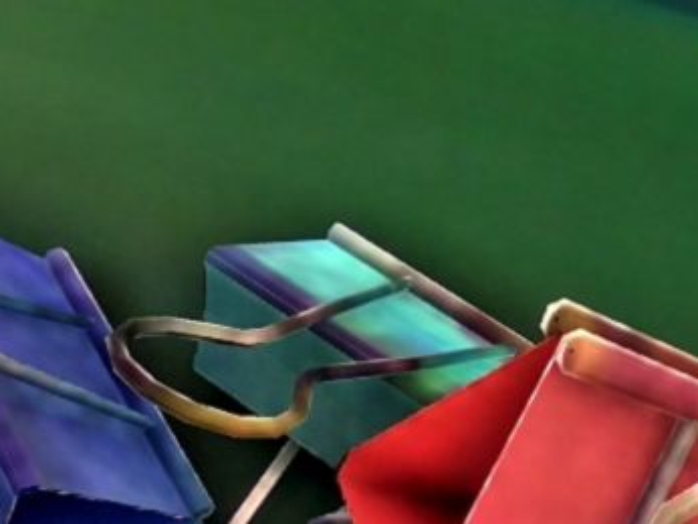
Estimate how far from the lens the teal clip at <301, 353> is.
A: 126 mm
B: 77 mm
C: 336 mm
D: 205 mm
A
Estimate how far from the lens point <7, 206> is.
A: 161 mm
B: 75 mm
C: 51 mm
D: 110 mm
A
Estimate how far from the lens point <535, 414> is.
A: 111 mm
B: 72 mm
B
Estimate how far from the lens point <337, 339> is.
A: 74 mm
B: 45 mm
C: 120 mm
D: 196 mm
C
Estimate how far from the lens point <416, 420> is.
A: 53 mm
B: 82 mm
B
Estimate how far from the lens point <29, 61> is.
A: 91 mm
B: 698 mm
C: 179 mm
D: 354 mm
C
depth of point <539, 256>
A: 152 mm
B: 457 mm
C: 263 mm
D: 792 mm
A
